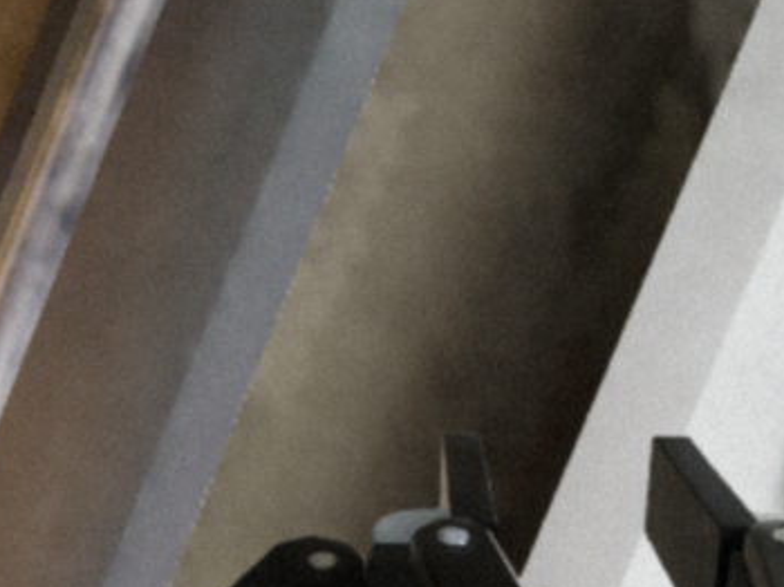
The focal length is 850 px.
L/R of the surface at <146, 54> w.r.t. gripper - Left
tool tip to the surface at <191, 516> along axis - 4.1 centimetres
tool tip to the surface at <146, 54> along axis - 11.4 centimetres
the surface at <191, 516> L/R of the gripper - Left
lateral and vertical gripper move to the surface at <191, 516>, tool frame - 8.4 centimetres to the left, then 2.9 centimetres down
